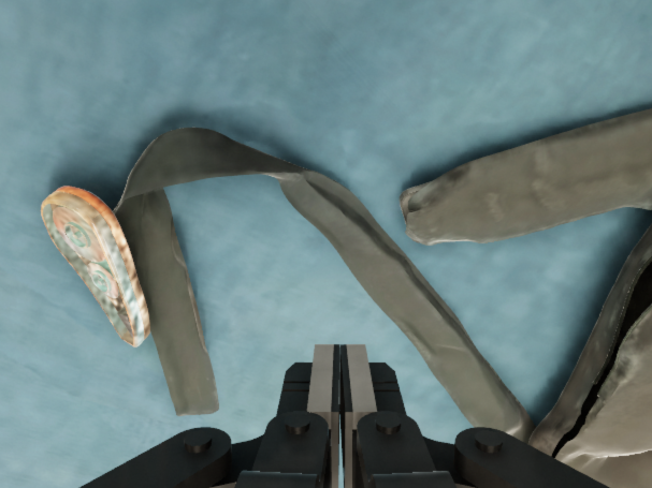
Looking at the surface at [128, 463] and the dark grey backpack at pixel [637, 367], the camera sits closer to the surface at [128, 463].
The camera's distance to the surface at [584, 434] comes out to 28 cm.
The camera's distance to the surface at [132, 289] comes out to 26 cm.
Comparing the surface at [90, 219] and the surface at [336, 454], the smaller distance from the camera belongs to the surface at [336, 454].
